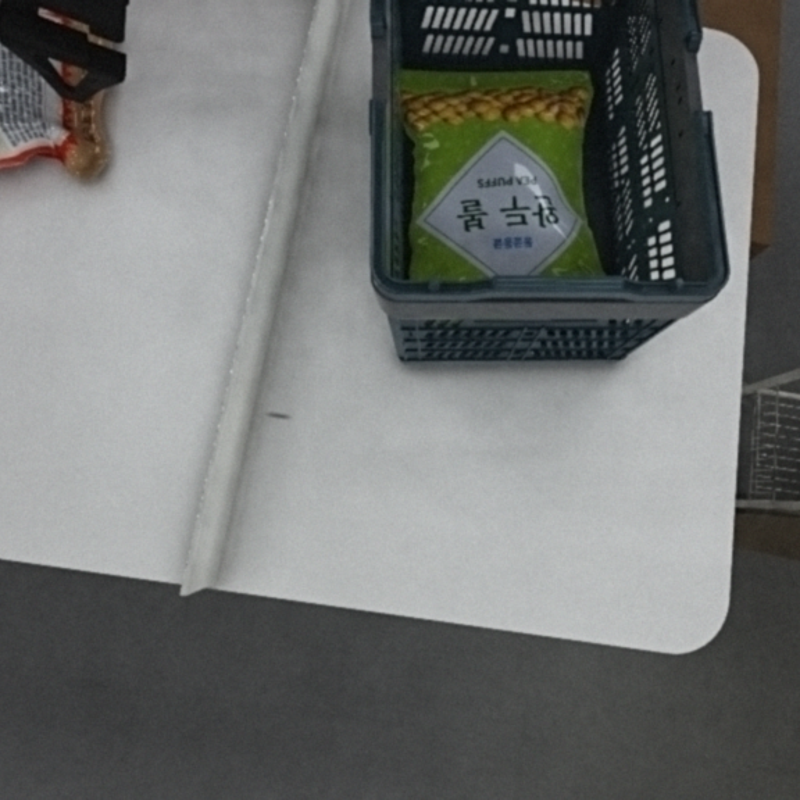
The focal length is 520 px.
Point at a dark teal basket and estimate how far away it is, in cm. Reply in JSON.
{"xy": [589, 339], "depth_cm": 38.4}
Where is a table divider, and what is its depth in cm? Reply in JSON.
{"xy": [322, 56], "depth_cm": 47.1}
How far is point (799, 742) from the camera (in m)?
1.118
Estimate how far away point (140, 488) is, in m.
0.406
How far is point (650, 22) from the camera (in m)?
0.377
